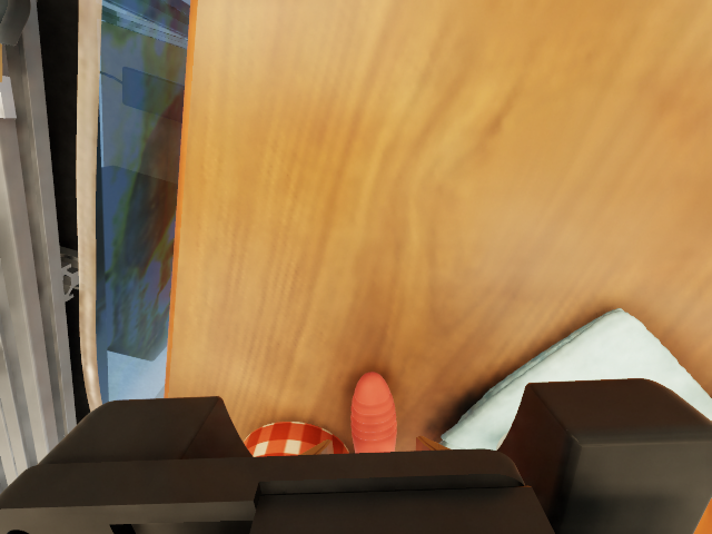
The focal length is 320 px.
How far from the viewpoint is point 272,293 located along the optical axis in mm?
142

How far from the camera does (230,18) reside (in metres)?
0.10

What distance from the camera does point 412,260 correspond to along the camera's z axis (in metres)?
0.13

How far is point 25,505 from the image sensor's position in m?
0.03

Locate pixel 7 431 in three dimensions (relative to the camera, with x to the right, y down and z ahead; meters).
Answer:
(-0.188, 0.088, 0.173)

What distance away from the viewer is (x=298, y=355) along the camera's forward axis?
15.6 cm

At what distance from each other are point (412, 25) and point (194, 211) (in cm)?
10.2

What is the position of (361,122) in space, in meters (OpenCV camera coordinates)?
(0.002, -0.050, 0.112)

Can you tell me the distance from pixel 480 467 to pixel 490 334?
0.406 ft

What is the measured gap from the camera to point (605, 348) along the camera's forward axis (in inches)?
5.43

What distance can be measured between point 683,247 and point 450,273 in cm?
9.2

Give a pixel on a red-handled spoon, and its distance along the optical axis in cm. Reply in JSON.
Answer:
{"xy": [369, 388], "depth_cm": 15.0}

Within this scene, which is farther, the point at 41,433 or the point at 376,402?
the point at 41,433

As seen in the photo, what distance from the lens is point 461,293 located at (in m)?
0.14

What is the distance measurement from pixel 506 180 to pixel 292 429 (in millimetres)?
156

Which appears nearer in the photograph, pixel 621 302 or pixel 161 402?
pixel 161 402

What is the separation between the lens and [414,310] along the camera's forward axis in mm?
144

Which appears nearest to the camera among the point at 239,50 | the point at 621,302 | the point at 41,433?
the point at 239,50
